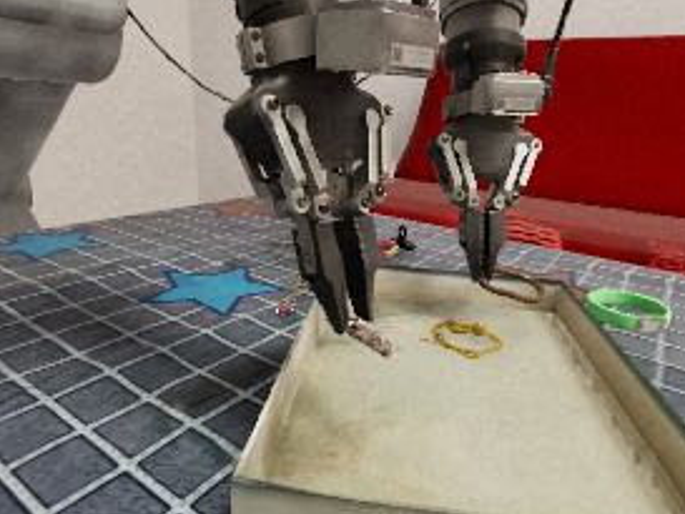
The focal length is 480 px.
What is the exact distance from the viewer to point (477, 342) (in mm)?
374

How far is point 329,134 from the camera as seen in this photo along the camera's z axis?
246 millimetres

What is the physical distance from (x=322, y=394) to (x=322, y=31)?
204 mm

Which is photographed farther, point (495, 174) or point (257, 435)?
point (495, 174)

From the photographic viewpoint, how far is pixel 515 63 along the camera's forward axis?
392mm

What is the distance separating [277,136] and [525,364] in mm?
245

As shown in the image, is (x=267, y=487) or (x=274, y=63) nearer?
(x=267, y=487)

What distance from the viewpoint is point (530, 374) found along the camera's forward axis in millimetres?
331

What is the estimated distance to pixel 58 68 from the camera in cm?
63.7

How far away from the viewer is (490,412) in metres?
0.286

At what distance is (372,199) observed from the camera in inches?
10.48

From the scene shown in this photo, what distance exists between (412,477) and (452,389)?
0.084 metres

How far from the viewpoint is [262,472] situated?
0.226m

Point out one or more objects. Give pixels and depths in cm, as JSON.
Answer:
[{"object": "rectangular tray", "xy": [545, 414], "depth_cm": 28.8}, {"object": "green bangle", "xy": [653, 307], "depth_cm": 45.0}]

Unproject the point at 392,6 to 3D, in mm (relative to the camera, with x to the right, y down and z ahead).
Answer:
(20, -98, 189)

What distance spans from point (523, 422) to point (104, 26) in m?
0.666

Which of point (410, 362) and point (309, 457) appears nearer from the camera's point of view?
point (309, 457)

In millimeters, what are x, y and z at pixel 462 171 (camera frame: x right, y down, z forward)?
(98, -68, 385)
